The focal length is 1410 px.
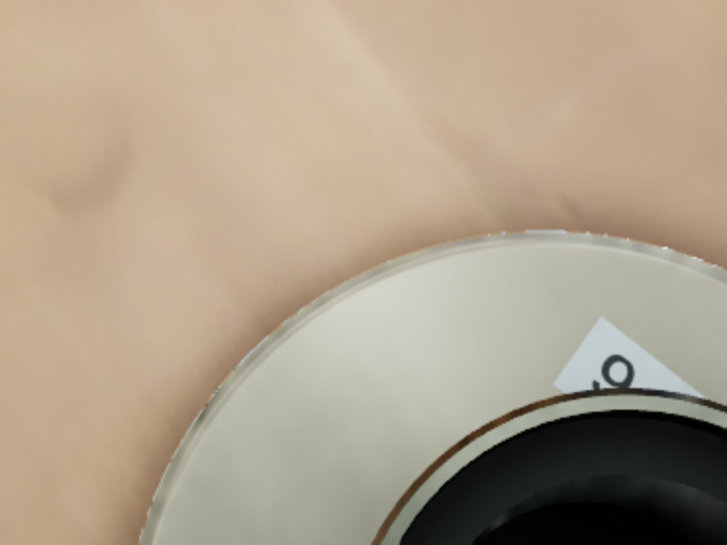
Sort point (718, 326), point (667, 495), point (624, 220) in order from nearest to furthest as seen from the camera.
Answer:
point (667, 495)
point (718, 326)
point (624, 220)

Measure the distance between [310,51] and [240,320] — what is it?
0.038m

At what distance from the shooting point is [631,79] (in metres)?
0.188

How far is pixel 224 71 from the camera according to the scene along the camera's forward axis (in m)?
0.191

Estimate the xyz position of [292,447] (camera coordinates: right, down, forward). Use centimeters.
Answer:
(-0.8, 2.0, 16.1)

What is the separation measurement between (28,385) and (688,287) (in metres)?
0.084

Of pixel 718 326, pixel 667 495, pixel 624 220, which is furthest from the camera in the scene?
pixel 624 220

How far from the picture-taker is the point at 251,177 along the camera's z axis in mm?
187

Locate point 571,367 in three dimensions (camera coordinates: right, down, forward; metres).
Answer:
(0.024, 0.011, 0.161)

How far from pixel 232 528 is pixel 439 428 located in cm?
2.6

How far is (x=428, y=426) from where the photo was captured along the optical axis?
0.161 m

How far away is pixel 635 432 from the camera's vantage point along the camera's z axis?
100mm

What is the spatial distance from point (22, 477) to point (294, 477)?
0.132 feet

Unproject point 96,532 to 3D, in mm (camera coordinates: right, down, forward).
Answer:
(-33, 32, 177)

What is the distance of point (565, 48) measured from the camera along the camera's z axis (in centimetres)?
18.9

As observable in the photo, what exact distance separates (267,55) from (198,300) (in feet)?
0.114

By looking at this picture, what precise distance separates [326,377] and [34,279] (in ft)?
0.151

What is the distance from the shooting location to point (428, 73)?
189 mm

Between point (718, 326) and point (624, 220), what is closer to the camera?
point (718, 326)

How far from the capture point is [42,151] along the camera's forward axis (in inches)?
7.45

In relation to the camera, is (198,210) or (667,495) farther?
(198,210)

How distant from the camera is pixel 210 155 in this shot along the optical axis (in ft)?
0.617
